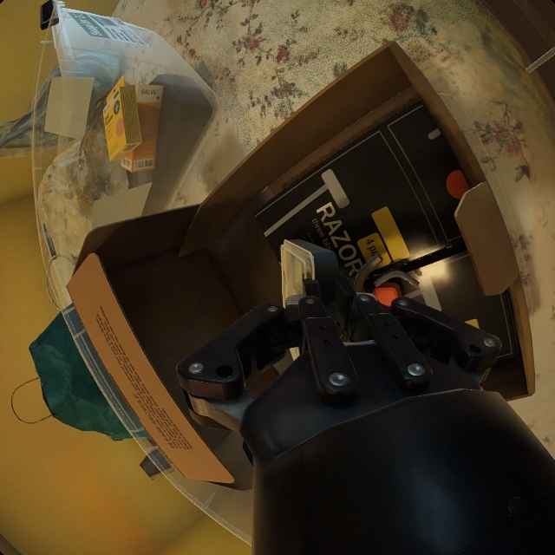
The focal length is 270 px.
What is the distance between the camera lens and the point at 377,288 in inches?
8.35

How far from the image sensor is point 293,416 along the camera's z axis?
2.67 inches

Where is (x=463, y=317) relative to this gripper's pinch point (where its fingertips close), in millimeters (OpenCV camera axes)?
(126, 27, 12)

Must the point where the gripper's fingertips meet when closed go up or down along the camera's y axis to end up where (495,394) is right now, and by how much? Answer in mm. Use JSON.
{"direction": "down", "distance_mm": 18}

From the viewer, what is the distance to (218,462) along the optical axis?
0.699ft

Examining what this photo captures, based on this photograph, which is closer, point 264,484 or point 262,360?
point 264,484

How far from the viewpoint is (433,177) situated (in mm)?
165

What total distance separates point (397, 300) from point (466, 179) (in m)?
0.113

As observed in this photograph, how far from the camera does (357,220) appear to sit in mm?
215

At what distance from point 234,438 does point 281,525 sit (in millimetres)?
332

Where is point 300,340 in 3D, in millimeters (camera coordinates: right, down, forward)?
(11, 30, 126)

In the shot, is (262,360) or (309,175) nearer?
(262,360)

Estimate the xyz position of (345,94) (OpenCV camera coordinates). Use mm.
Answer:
(53, -141, 170)

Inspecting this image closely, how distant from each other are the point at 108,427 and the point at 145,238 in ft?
1.098

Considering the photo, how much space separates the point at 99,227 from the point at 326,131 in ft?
0.769

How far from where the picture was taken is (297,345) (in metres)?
0.127

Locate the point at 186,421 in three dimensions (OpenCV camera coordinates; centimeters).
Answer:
(-8.3, 13.1, 21.0)

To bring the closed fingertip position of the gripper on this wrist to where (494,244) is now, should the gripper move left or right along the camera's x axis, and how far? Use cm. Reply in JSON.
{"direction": "right", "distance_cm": 9.5}

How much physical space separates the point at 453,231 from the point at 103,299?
299mm

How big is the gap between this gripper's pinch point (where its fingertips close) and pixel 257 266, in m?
0.214

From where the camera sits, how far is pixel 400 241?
0.199 meters

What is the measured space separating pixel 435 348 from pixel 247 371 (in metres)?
0.090

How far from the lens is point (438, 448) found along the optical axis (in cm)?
2.9

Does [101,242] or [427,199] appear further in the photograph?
[101,242]

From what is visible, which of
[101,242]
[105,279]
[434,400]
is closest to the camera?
[434,400]

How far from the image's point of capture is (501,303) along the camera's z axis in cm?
15.9

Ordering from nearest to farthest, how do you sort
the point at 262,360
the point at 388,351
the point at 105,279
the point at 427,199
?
the point at 388,351
the point at 262,360
the point at 427,199
the point at 105,279
